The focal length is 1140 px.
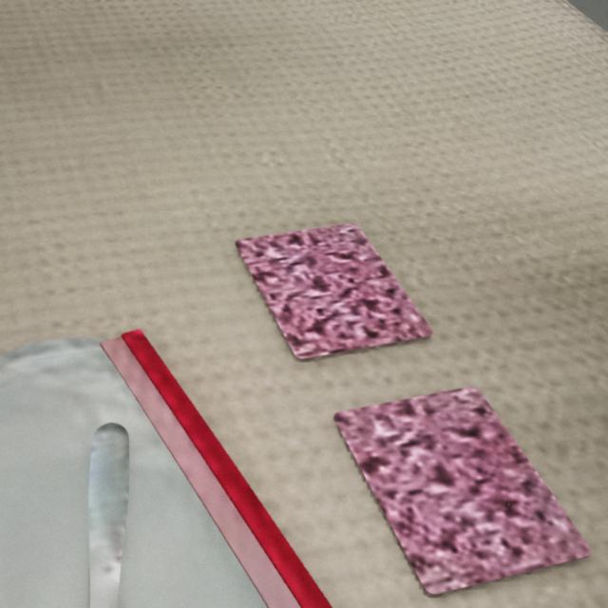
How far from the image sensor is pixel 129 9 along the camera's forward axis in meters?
0.71

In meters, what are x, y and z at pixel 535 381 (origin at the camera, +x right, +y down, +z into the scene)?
(0.089, 0.030, 0.436)

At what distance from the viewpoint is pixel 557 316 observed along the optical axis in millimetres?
471

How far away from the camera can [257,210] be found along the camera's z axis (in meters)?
0.53

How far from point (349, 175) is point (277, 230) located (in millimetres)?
63

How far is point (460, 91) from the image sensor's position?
64.0cm

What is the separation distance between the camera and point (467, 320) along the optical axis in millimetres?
465

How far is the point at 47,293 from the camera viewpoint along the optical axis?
465mm

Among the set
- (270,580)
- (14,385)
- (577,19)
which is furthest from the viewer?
(577,19)

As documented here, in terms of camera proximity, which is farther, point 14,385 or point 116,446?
point 14,385

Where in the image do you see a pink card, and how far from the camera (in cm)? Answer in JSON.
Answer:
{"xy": [416, 446], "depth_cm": 39.9}

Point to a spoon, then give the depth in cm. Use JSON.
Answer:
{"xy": [110, 503], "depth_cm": 36.5}

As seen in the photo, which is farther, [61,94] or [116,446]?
[61,94]

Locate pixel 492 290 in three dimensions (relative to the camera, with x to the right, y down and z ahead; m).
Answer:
(0.080, -0.006, 0.484)

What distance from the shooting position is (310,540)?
1.198 ft

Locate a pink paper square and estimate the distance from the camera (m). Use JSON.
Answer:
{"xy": [326, 316], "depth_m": 0.458}

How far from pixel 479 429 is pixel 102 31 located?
0.39 meters

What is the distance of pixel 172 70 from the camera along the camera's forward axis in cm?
64.2

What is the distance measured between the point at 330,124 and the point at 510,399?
22.5 cm

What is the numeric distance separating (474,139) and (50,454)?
0.31 metres
